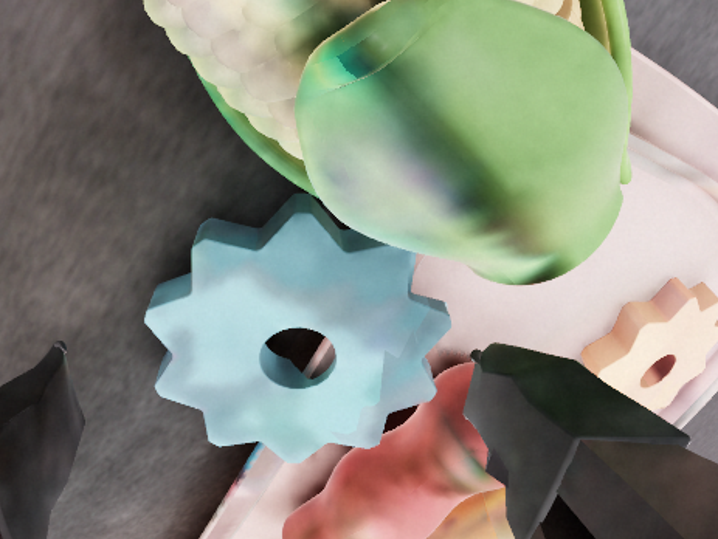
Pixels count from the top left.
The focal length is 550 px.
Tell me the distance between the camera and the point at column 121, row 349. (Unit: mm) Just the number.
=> 99
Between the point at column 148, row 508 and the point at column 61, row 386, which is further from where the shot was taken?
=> point at column 148, row 508
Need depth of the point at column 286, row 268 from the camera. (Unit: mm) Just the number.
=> 84
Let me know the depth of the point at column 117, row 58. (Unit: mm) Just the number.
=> 69
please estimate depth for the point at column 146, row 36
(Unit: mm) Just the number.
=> 68
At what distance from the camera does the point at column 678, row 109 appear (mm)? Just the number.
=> 88
